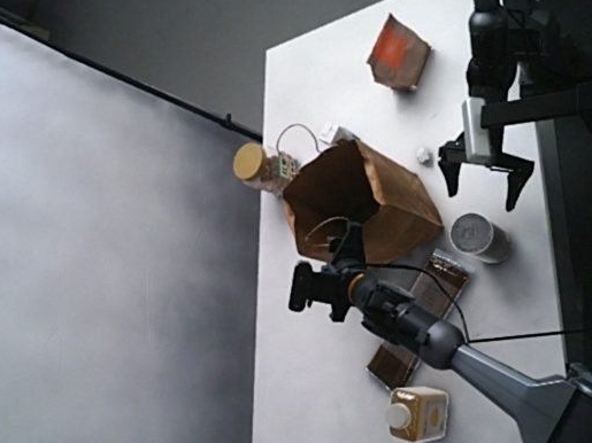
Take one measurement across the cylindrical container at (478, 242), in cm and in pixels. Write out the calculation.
Physical size: about 6.8 cm
Edges: (472, 255), (489, 220)
Size in pixels = sqrt((489 - 472)^2 + (255 - 220)^2) = 39 px
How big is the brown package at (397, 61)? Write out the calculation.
Physical size: about 13.2 cm
Edges: (386, 86), (412, 31)
Size in pixels = sqrt((412 - 386)^2 + (86 - 31)^2) = 61 px
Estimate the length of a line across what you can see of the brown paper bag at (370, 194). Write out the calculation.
Physical size: about 30.7 cm
Edges: (283, 192), (429, 196)
Size in pixels = sqrt((429 - 283)^2 + (196 - 192)^2) = 146 px
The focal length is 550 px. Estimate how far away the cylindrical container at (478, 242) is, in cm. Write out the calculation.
Distance from the camera = focal length * physical size / size in pixels = 550 * 6.8 / 39 = 95.9 cm
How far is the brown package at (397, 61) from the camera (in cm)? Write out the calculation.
Distance from the camera = focal length * physical size / size in pixels = 550 * 13.2 / 61 = 119.0 cm
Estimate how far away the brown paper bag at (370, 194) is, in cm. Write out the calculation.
Distance from the camera = focal length * physical size / size in pixels = 550 * 30.7 / 146 = 115.7 cm
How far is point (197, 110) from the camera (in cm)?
162.7
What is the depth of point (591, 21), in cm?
107.1
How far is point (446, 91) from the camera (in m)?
1.21
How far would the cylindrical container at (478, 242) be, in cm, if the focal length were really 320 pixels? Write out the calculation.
Distance from the camera = focal length * physical size / size in pixels = 320 * 6.8 / 39 = 55.8 cm
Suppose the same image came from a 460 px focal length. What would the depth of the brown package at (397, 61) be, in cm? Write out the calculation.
Distance from the camera = focal length * physical size / size in pixels = 460 * 13.2 / 61 = 99.5 cm
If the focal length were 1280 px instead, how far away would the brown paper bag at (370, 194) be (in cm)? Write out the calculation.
Distance from the camera = focal length * physical size / size in pixels = 1280 * 30.7 / 146 = 269.2 cm
